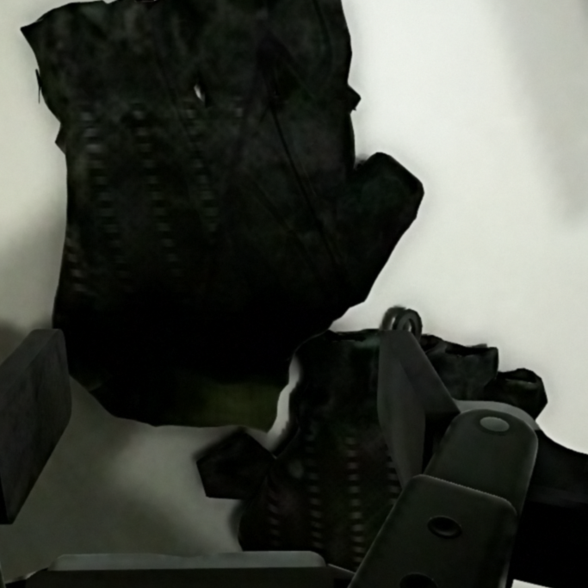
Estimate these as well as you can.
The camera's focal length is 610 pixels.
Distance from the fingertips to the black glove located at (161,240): 85 millimetres.
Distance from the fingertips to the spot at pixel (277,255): 82 millimetres.
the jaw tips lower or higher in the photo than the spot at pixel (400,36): Lower.
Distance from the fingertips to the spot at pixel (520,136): 157 millimetres.
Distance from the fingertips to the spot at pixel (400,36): 143 millimetres.
